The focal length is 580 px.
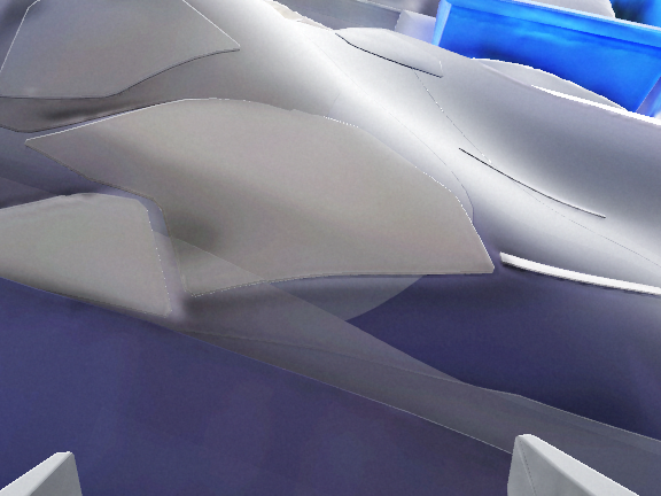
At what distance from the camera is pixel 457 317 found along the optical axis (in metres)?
0.255

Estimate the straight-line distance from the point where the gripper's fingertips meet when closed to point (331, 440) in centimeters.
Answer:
10.3

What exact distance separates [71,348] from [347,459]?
0.105 m

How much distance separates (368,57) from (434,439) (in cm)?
31.1

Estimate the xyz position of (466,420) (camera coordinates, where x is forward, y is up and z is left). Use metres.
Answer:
(0.233, -0.068, -0.053)

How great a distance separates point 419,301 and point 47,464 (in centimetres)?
17.6

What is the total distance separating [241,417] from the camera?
204 millimetres

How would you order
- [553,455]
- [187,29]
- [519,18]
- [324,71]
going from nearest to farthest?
[553,455] < [187,29] < [324,71] < [519,18]

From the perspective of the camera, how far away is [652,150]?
0.458 meters

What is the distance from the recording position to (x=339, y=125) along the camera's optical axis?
271 millimetres

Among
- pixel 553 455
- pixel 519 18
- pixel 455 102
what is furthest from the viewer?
pixel 519 18

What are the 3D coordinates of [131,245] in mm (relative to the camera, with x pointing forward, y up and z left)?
(213, 1, 75)

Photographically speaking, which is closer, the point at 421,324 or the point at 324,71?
the point at 421,324

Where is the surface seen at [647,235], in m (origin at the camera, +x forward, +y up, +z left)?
(0.385, 0.008, -0.201)

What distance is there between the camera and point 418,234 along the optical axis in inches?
10.27

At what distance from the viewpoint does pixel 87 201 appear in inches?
8.45

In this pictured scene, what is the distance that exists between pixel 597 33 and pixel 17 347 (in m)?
0.984

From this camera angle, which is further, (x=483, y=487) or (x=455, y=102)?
(x=455, y=102)

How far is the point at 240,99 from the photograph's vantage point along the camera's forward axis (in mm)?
249

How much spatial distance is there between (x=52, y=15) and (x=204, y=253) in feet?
0.443

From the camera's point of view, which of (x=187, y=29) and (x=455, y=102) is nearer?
(x=187, y=29)

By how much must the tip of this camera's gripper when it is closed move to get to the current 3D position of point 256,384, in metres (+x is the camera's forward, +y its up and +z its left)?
(0.099, -0.007, 0.020)

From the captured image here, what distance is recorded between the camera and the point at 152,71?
244 millimetres

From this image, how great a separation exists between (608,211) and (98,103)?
32.7cm

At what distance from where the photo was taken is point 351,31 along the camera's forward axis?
48.9cm

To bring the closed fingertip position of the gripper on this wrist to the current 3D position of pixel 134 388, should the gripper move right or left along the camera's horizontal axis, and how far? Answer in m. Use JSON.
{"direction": "left", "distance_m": 0.062}

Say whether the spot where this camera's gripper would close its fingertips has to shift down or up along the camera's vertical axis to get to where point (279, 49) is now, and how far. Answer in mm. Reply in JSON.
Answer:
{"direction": "up", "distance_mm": 140}
